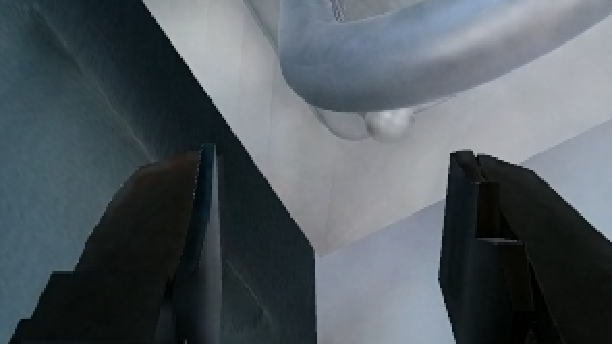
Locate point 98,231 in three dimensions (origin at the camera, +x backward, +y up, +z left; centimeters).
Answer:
(-10.6, -0.8, 2.6)

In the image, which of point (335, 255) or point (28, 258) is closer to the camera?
point (28, 258)

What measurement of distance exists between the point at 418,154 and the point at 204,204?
240 millimetres

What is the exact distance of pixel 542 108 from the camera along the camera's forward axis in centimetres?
33.3

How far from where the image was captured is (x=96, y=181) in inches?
13.30

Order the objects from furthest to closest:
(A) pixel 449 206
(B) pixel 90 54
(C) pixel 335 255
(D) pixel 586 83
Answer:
(B) pixel 90 54, (C) pixel 335 255, (D) pixel 586 83, (A) pixel 449 206

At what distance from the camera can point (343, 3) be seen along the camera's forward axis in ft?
0.68

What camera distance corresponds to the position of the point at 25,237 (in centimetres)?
26.7

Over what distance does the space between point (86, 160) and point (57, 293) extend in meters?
0.26

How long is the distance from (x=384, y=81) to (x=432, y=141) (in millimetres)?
186

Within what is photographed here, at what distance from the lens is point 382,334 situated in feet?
0.99

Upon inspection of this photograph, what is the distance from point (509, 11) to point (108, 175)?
242 mm

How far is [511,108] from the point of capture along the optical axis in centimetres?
33.2

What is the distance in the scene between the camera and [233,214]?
1.609ft

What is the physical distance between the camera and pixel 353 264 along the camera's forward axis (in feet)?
1.14

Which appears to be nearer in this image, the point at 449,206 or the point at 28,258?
the point at 449,206

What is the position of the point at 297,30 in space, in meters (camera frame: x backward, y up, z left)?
(-0.184, 0.031, 0.002)
